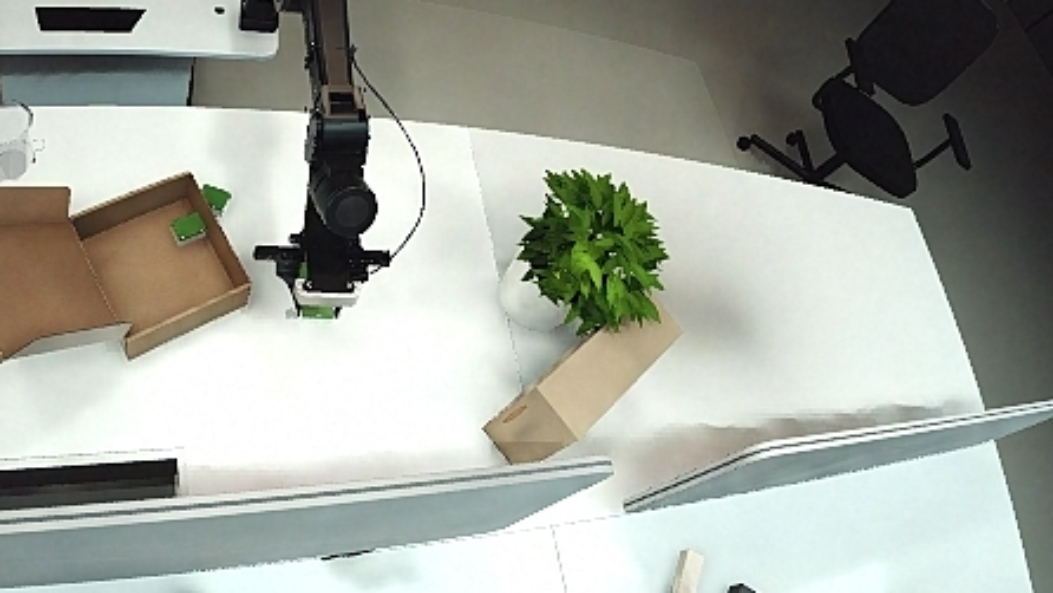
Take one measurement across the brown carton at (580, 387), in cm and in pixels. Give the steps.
Physical size ≈ 31.5 cm
Endpoints: (505, 455), (666, 312)
Size in the image = √((666 − 505)² + (455 − 312)²) = 215 px
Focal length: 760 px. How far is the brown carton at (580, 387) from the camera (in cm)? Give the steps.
Depth = focal length × physical size ÷ size in the image = 760 × 31.5 ÷ 215 = 111.3 cm
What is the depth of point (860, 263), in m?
1.73
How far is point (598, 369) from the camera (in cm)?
100.9
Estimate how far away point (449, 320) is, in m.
1.14
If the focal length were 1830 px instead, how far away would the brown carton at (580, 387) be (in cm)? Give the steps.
Depth = focal length × physical size ÷ size in the image = 1830 × 31.5 ÷ 215 = 268.1 cm
